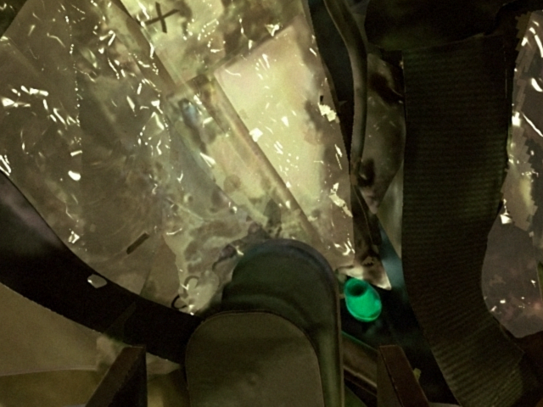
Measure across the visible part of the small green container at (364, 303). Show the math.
Actual span ≈ 2.1 cm
Endpoints: (345, 284), (377, 316)
Apparent span = √((377 - 345)² + (316 - 284)²) = 45 px
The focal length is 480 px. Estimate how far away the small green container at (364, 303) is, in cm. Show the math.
Distance = focal length × actual span / apparent span = 480 × 2.1 / 45 = 22.4 cm
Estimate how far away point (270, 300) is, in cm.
17.7
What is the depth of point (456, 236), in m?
0.16
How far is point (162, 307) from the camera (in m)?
0.17
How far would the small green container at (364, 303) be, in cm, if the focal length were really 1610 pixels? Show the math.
Distance = focal length × actual span / apparent span = 1610 × 2.1 / 45 = 75.1 cm
